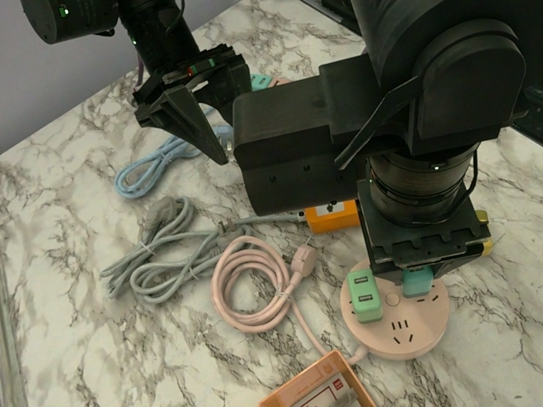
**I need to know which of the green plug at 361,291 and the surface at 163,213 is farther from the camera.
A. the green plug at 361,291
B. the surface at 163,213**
B

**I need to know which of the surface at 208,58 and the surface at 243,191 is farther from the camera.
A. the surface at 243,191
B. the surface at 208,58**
A

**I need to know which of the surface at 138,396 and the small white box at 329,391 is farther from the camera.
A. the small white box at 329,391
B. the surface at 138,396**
B

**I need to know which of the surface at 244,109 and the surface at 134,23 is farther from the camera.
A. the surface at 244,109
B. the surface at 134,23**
B

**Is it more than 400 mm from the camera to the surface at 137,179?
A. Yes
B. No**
A

